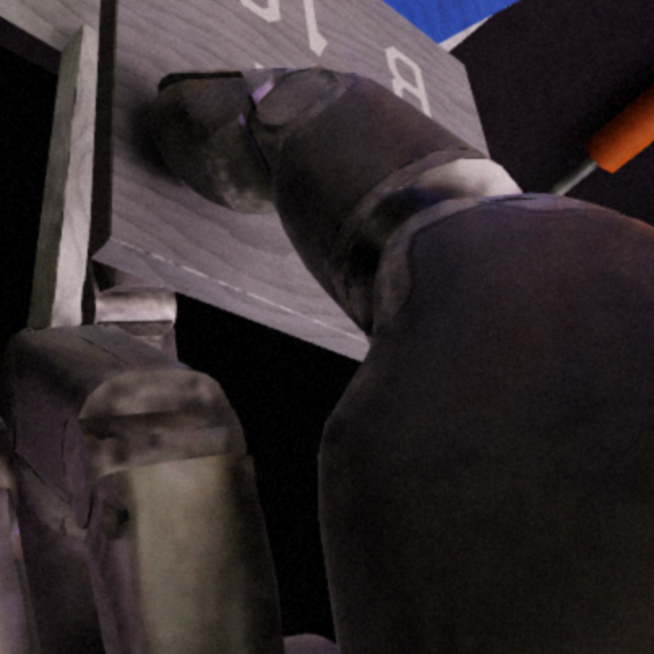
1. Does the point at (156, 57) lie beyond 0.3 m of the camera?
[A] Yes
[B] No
[B] No
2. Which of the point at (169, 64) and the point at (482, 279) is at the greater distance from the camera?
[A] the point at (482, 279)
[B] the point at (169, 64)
[B] the point at (169, 64)
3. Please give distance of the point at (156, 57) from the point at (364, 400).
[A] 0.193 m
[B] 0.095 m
[B] 0.095 m
